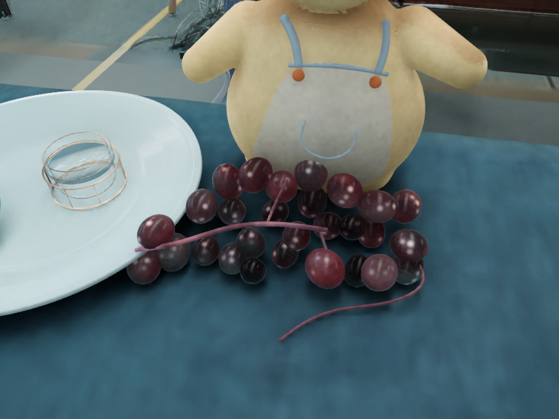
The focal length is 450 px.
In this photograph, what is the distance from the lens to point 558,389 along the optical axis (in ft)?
0.672

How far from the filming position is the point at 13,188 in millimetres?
290

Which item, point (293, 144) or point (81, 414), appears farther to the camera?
point (293, 144)

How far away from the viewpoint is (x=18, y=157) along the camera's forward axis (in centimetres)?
31.3

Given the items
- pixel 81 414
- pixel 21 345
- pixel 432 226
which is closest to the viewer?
pixel 81 414

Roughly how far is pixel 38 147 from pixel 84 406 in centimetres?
20.1

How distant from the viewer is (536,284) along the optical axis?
244mm

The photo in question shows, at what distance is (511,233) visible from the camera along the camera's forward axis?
0.883ft

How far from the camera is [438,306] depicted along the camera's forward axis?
23.4 centimetres

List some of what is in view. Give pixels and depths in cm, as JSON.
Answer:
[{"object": "small clear jar", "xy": [110, 184], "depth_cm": 27.7}]

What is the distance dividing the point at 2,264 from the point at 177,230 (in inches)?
3.83

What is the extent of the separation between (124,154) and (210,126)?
0.227 feet

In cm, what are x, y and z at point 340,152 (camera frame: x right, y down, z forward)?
(3.2, -3.1, 24.3)

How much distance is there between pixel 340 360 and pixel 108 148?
182 mm

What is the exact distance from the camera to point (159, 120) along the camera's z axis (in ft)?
1.059

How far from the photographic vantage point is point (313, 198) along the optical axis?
251 mm

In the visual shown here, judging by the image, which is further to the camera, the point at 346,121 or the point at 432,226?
the point at 432,226

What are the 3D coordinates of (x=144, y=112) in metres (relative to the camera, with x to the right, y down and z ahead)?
(-0.100, -0.072, 0.331)
